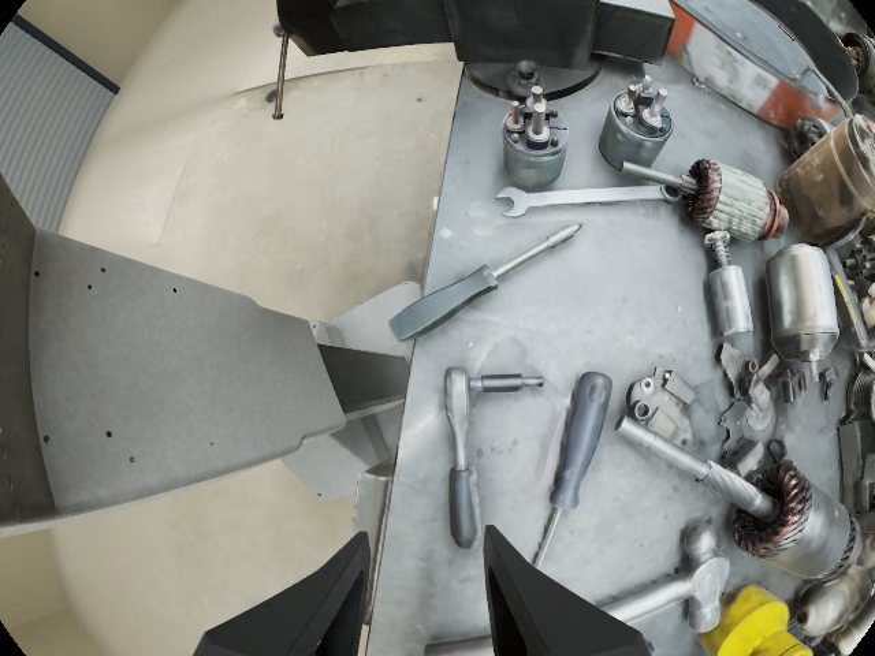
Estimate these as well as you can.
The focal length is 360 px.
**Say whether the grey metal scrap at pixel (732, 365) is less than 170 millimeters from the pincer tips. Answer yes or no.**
No.

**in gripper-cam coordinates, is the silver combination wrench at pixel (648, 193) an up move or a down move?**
Up.

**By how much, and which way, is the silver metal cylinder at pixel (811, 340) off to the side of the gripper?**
Right by 266 millimeters.

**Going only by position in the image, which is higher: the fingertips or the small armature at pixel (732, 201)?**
The small armature at pixel (732, 201).

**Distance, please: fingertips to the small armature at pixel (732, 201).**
280 millimeters.

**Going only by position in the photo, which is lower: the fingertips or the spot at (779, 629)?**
The spot at (779, 629).

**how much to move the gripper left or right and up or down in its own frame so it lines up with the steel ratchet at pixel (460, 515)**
Right by 19 millimeters; down by 71 millimeters.

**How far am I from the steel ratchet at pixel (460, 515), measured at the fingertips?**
120 millimeters.

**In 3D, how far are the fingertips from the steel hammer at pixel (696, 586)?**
242 millimeters.

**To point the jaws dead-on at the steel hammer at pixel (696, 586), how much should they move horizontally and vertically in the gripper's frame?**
Right by 201 millimeters; down by 130 millimeters.

